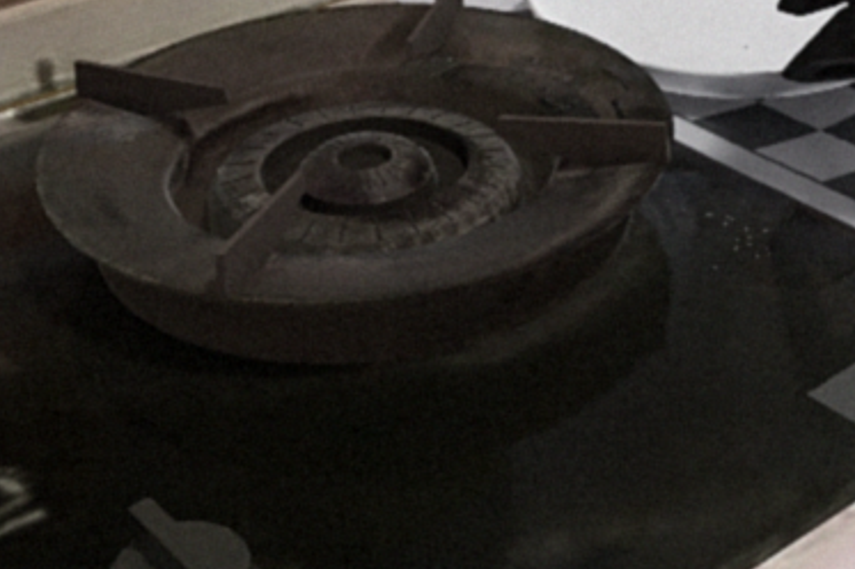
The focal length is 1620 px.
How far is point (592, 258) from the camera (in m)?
0.639
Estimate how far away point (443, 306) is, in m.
0.603
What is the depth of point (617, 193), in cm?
62.1
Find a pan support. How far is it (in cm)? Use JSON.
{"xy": [539, 92], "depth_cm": 71.3}
